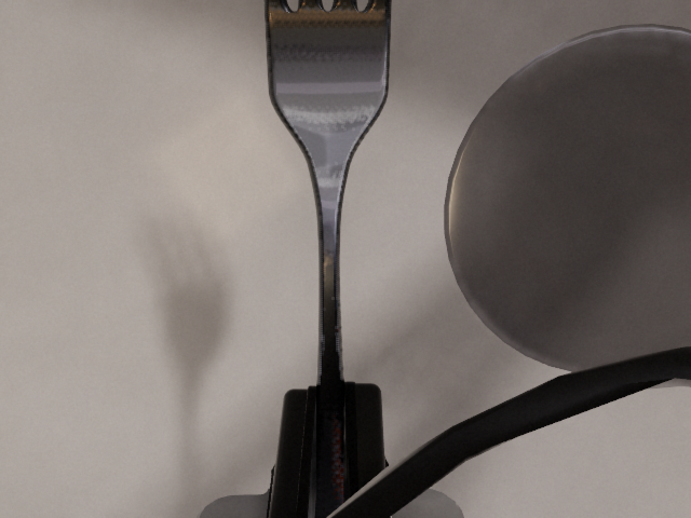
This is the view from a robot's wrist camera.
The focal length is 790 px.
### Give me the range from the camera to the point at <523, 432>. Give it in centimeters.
8.9

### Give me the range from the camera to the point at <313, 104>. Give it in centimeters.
14.0

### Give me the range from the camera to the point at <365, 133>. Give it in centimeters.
14.0

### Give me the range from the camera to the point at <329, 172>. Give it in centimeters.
13.8

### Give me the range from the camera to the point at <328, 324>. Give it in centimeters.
14.2

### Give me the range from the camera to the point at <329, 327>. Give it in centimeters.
14.2

